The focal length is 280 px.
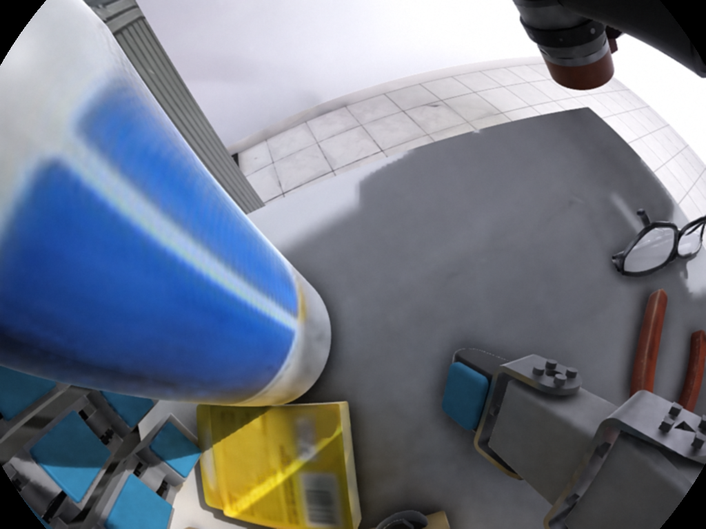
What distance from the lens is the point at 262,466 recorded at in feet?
0.299

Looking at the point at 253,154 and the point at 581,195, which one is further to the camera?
the point at 253,154

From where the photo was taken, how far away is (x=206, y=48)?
1.039 metres

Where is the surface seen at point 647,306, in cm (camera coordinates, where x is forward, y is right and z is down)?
(9.4, 16.8, 2.4)

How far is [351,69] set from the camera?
1489 millimetres

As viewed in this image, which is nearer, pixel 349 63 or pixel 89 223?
pixel 89 223

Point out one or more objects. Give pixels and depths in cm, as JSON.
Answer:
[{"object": "black eyeglasses", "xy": [643, 259], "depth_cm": 10.4}, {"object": "orange pliers", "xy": [647, 372], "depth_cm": 7.6}]

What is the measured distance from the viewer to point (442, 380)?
112 mm

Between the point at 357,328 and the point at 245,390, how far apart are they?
0.223 feet

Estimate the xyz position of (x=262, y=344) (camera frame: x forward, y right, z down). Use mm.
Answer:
(68, -24, 21)

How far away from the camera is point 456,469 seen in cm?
9.3

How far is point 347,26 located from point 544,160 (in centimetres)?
171.2

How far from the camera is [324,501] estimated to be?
81 mm

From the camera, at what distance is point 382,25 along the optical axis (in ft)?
4.169

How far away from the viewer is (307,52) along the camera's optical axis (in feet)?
4.268

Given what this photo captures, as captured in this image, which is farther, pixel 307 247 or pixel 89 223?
pixel 307 247

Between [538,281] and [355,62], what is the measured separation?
73.21 inches

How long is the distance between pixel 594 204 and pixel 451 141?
10.9 centimetres
